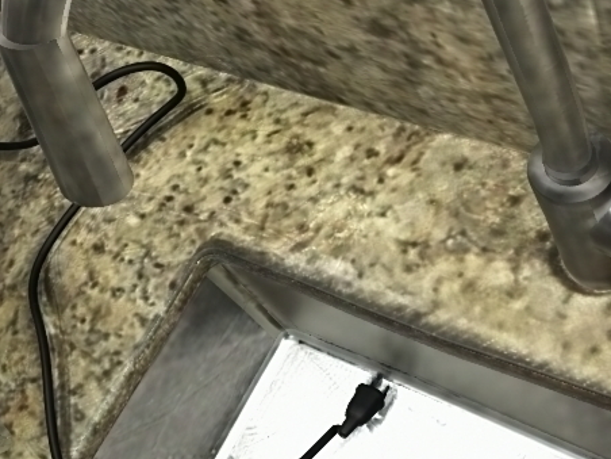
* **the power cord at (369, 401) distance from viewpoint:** 28.5 inches.
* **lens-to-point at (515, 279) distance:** 23.0 inches.
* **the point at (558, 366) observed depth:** 21.5 inches.
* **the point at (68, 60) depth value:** 14.7 inches.
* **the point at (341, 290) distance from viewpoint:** 24.7 inches.
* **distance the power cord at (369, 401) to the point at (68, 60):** 16.6 inches.
